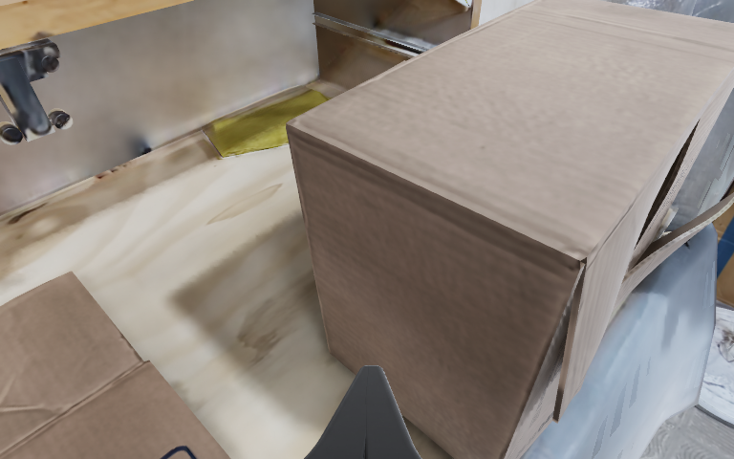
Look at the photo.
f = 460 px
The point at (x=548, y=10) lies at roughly 37.1 cm from the camera.
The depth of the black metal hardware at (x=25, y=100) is 25.5 cm.
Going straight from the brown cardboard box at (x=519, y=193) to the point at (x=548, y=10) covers 25.5 cm.
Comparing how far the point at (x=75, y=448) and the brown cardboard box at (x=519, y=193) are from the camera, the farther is the point at (x=75, y=448).
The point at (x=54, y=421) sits 33.4 cm from the camera.
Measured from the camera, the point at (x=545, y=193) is 19.1 cm away.
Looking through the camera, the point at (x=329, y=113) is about 24.9 cm away.
